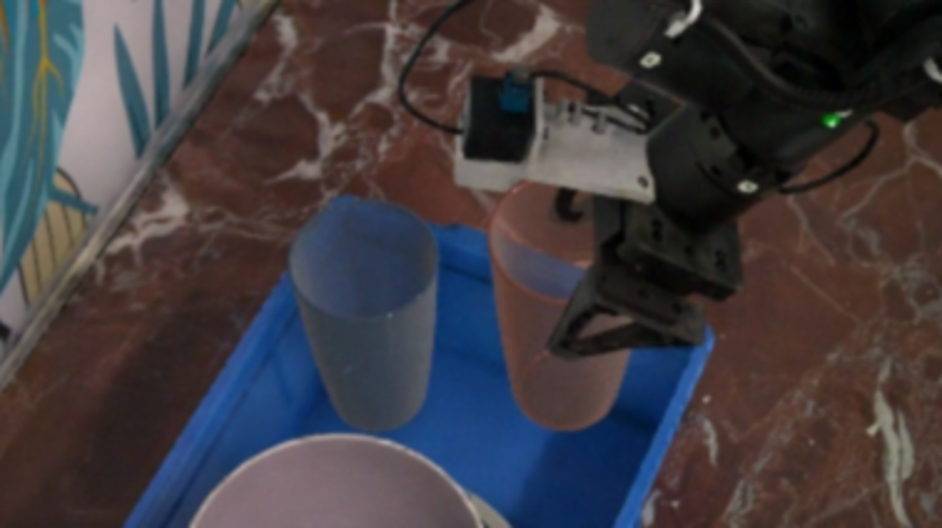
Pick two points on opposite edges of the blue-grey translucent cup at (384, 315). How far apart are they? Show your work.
Real span ≈ 7.5 cm
Opposite edges: (302, 315), (436, 315)
Apparent span = 436 − 302 = 134 px
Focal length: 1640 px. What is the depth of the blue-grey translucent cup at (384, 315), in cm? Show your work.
Distance from the camera = focal length × real span / apparent span = 1640 × 7.5 / 134 = 91.8 cm
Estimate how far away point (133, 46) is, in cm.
111.7
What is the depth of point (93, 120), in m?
1.095
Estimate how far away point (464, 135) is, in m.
0.736
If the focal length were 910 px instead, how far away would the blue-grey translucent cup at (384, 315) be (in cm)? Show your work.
Distance from the camera = focal length × real span / apparent span = 910 × 7.5 / 134 = 50.9 cm
